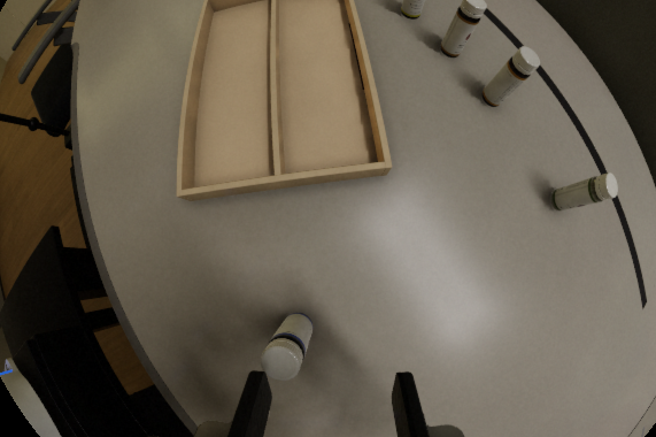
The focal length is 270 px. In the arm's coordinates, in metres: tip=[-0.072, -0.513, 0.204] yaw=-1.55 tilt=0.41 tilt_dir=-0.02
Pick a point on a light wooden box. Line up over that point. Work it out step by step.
Light wooden box: at (261, 129)
Where the gripper would land: (333, 318)
Gap right in the image ≈ -0.065 m
Gap up in the image ≈ 0.161 m
Image right, in the arm's axes = (cos(yaw), sin(yaw)) = (cos(-1.55), sin(-1.55)) = (0.021, -1.000)
Image up, in the arm's axes = (-sin(yaw), cos(yaw)) = (1.000, 0.021)
Move = gap right × image right + gap up × image up = -0.065 × (0.021, -1.000) + 0.161 × (1.000, 0.021) = (0.160, 0.068) m
Target = tip + move = (-0.072, -0.513) + (0.160, 0.068) = (0.088, -0.445) m
Length of the move = √(0.160² + 0.068²) = 0.174 m
Lined up already (within 0.02 m)? 0.174 ≥ 0.02, so no
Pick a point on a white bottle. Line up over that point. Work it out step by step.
White bottle: at (292, 329)
Where the gripper would land: (333, 318)
Gap right in the image ≈ -0.026 m
Gap up in the image ≈ 0.005 m, ignoring height (the point only appears below the landing spot because of the viewpoint)
Image right, in the arm's axes = (cos(yaw), sin(yaw)) = (cos(-1.55), sin(-1.55)) = (0.021, -1.000)
Image up, in the arm's axes = (-sin(yaw), cos(yaw)) = (1.000, 0.021)
Move = gap right × image right + gap up × image up = -0.026 × (0.021, -1.000) + 0.005 × (1.000, 0.021) = (0.004, 0.026) m
Target = tip + move = (-0.072, -0.513) + (0.004, 0.026) = (-0.068, -0.487) m
Length of the move = √(0.004² + 0.026²) = 0.026 m
Lined up already (within 0.02 m)? 0.026 ≥ 0.02, so no
